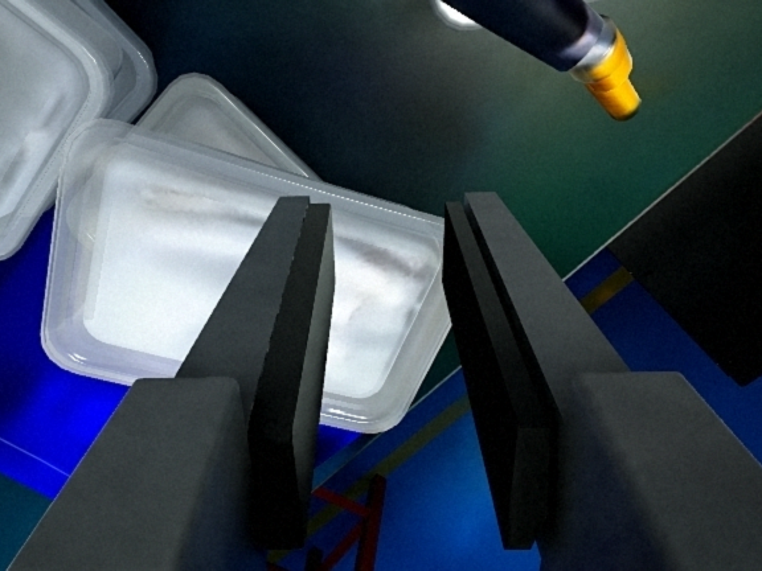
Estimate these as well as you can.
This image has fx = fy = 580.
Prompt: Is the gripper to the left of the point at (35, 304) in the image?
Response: no

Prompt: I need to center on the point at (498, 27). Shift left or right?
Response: right

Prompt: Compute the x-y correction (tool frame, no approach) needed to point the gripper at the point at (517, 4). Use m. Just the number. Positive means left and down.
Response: [-0.044, -0.025]

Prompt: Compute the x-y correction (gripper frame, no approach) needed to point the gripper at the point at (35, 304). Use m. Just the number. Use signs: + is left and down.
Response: [0.233, 0.168]

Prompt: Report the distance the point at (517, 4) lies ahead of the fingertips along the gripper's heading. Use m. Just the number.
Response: 0.133

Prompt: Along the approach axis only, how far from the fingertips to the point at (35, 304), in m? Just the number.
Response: 0.273

